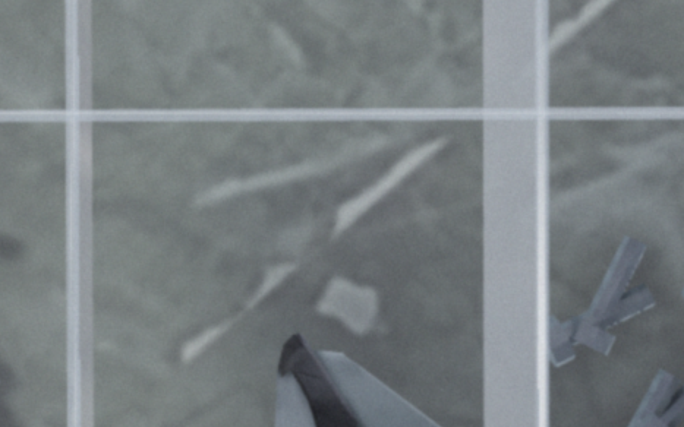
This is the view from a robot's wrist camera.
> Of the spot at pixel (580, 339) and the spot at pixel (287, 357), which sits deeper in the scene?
The spot at pixel (580, 339).
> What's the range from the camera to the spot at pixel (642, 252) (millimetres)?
198 millimetres.
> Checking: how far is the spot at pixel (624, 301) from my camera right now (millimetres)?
198 millimetres.
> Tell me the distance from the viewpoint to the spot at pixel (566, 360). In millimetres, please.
198 millimetres.
